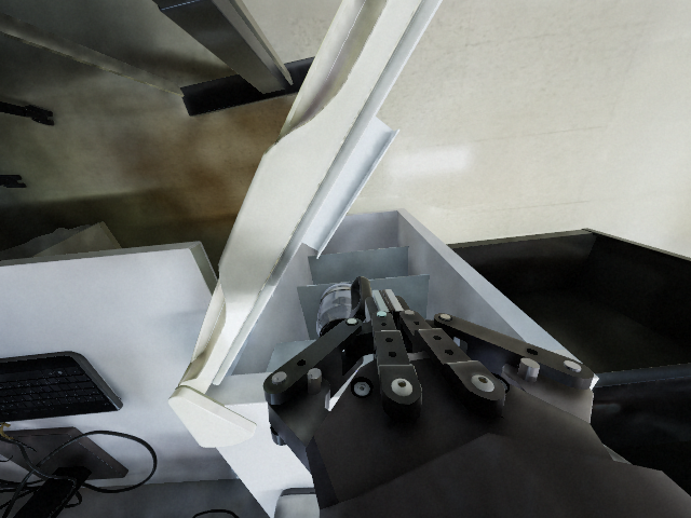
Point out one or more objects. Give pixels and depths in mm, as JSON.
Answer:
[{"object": "mini fridge door", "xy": [347, 142], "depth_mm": 144}, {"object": "black keyboard", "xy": [27, 390], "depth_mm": 413}]

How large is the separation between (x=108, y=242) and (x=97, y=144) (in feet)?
1.434

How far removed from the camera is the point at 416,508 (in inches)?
1.28

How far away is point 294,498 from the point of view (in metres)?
0.343

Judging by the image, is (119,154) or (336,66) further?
(119,154)

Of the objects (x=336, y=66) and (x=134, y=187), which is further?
(x=134, y=187)

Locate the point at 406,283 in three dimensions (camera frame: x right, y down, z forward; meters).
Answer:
(0.184, 0.073, 0.632)

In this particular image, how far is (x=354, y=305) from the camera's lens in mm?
531

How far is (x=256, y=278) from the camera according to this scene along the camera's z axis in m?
0.174

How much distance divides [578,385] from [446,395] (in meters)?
0.051

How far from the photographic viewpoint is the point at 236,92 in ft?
2.289

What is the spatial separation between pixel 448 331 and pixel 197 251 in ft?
1.148

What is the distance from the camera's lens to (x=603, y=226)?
1037 mm

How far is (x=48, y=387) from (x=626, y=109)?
193.6 centimetres

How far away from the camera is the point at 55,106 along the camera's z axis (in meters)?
0.793

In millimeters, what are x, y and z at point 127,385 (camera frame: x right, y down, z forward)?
(-457, 266, 439)

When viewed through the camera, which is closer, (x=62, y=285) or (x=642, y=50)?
(x=62, y=285)

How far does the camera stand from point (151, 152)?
2.842 feet
